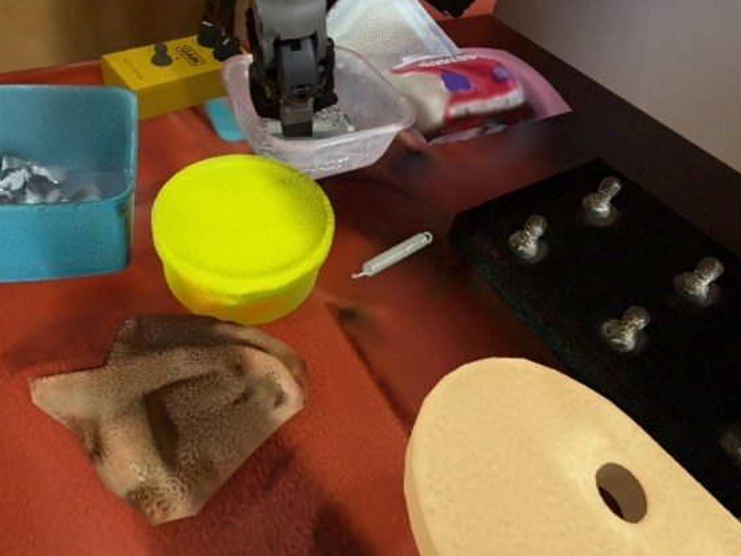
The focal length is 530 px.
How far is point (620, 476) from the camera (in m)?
0.10
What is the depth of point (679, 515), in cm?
9.4
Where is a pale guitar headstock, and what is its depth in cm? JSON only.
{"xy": [470, 454], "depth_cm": 9.5}
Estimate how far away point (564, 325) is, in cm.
27.7
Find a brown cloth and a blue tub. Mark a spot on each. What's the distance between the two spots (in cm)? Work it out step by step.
Brown cloth: pixel (235, 392), depth ~ 23.1 cm
Blue tub: pixel (91, 144), depth ~ 34.2 cm
Offset across the image ~ 16.1 cm
Depth offset = 34.2 - 23.1 = 11.1 cm
Total distance = sqrt(offset across the image**2 + depth offset**2) = sqrt(16.1**2 + 11.1**2) = 19.6 cm
